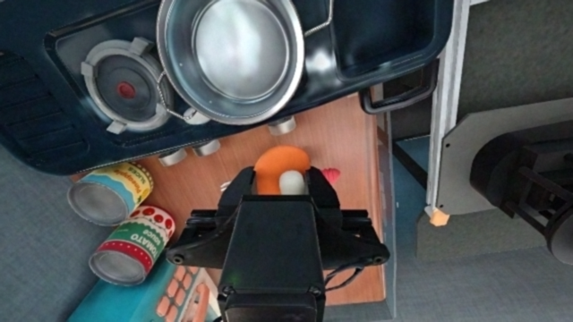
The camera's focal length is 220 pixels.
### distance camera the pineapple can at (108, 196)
0.250 meters

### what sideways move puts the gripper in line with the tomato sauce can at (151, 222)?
Left: 0.177 meters

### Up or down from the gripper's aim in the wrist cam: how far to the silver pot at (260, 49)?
Up: 0.082 meters

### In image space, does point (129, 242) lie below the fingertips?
Yes

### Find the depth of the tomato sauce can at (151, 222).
0.298 meters

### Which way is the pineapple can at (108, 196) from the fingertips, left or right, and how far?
Left: 0.197 meters

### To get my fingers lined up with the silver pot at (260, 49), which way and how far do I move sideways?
Left: 0.016 meters

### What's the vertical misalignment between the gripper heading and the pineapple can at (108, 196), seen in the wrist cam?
Down: 0.066 meters

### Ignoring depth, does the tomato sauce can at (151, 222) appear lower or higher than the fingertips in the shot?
Lower

